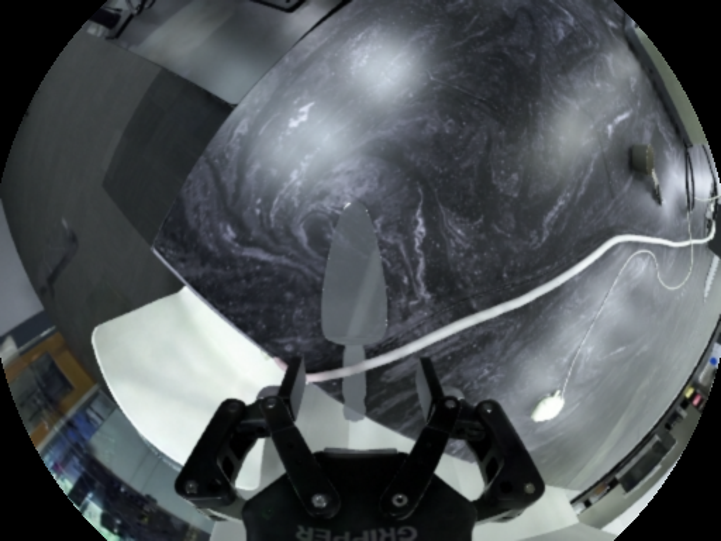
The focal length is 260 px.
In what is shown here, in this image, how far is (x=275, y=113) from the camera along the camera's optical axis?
0.573 ft

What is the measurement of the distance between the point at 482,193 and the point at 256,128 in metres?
0.198

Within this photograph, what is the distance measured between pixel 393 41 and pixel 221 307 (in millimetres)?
294

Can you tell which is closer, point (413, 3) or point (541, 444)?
point (413, 3)

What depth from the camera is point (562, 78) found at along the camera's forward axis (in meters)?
0.154

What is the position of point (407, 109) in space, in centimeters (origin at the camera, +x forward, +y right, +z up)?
(17.5, 3.8, 13.0)

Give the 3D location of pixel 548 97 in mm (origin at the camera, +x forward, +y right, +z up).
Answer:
(164, 188, 172)

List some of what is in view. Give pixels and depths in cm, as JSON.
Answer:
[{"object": "white rounded case", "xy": [548, 407], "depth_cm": 25.3}, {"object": "grey serving utensil", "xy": [349, 299], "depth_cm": 21.3}, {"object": "white cable", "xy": [448, 328], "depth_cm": 19.3}]

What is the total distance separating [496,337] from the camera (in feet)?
0.780

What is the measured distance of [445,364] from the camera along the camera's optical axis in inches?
9.67

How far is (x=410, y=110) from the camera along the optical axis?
17.6cm

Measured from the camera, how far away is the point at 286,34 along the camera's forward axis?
0.706 feet

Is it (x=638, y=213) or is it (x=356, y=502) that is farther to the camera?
(x=638, y=213)

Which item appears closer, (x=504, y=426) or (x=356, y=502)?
(x=356, y=502)

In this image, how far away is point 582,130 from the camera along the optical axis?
17.1 cm

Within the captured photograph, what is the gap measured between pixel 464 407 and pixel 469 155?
0.613 ft

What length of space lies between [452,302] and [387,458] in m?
0.167

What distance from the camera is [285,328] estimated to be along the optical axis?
0.758 ft
